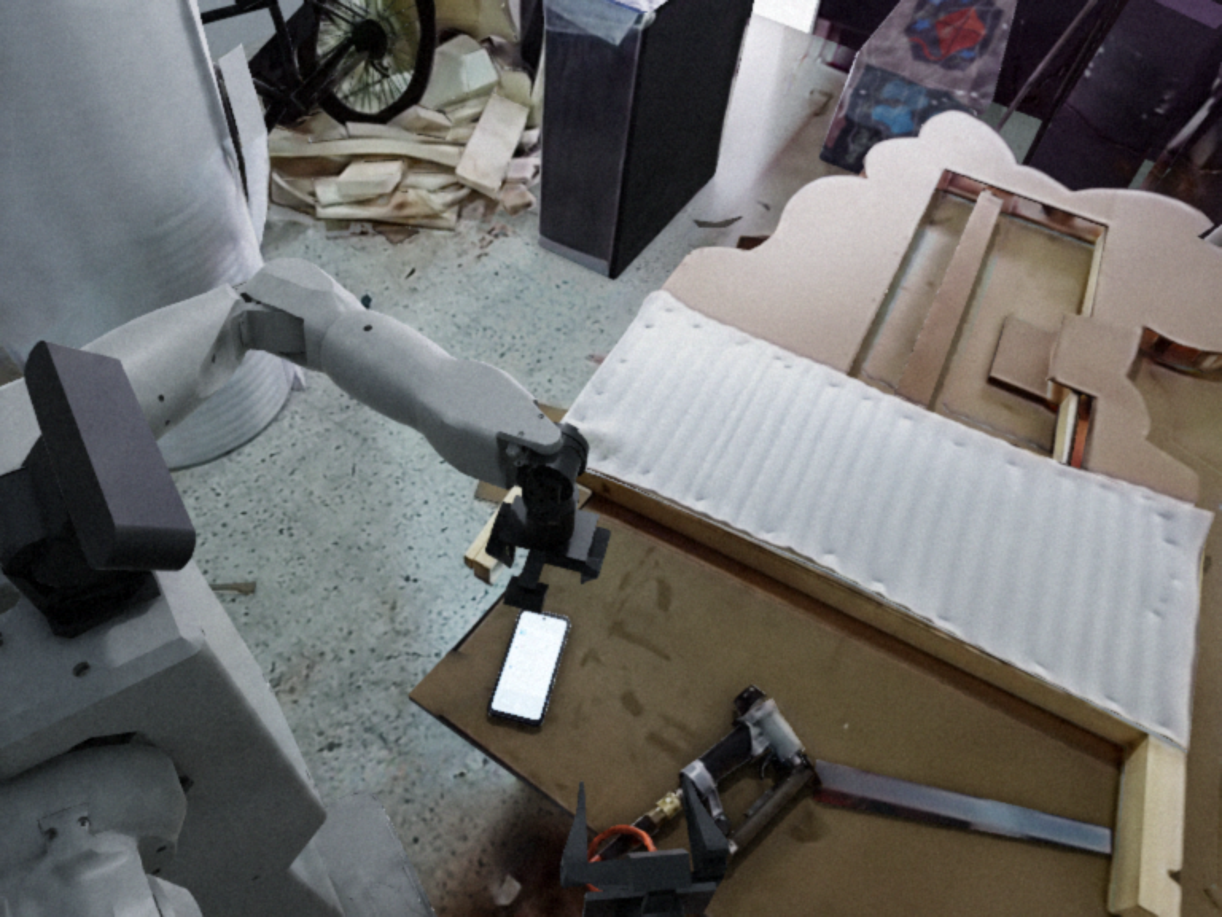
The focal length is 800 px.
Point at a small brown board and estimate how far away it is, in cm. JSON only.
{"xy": [1020, 344], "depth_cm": 169.5}
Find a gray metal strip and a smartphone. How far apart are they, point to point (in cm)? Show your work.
Gray metal strip: at (930, 809), depth: about 109.3 cm
Smartphone: at (527, 661), depth: about 116.6 cm
Offset in the image plane: about 58.7 cm
Depth offset = 116.6 - 109.3 = 7.3 cm
Total distance = sqrt(offset in the image plane^2 + depth offset^2) = sqrt(58.7^2 + 7.3^2) = 59.2 cm
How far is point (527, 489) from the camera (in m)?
0.81
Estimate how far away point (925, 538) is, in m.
1.28
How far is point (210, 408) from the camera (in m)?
2.40
